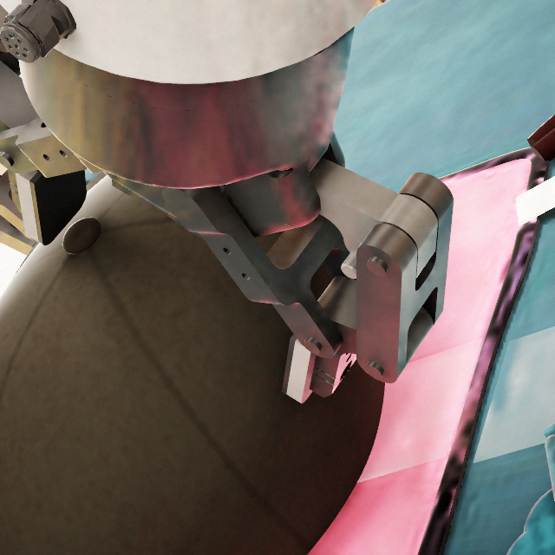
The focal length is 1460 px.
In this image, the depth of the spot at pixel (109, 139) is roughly 30.5 centimetres.
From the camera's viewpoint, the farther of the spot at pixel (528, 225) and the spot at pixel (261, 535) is the spot at pixel (528, 225).
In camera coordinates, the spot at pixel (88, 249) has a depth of 44.5 centimetres.
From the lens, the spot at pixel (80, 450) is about 42.2 centimetres away.
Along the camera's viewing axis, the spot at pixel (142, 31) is 26.1 centimetres out.
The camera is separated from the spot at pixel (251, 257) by 35.7 centimetres.
